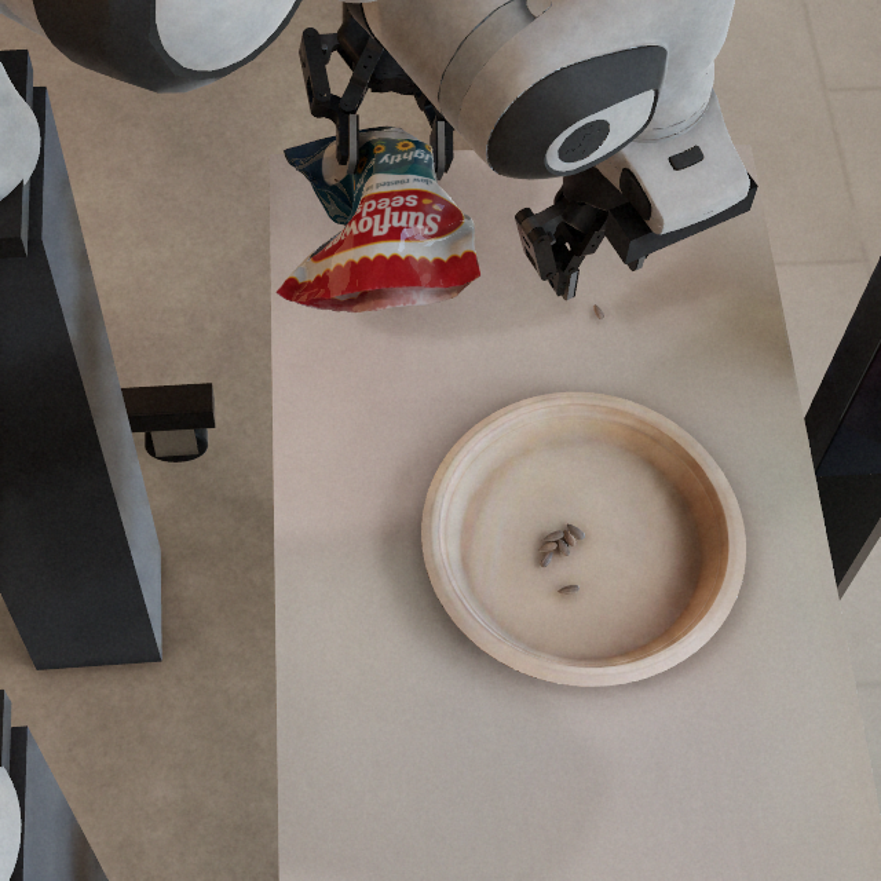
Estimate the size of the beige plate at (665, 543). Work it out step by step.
Physical size ≈ 22.0 cm
Opposite edges: (470, 428), (695, 652)
Size in pixels = √((695 - 470)² + (652 - 428)²) = 317 px
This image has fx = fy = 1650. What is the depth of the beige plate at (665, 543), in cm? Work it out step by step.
Distance from the camera = focal length · physical size / size in pixels = 1650 · 22.0 / 317 = 114.5 cm
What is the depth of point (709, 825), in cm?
105.7
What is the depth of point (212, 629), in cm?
189.9
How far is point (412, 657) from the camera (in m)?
1.104
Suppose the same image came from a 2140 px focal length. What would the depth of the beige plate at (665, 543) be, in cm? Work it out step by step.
Distance from the camera = focal length · physical size / size in pixels = 2140 · 22.0 / 317 = 148.5 cm
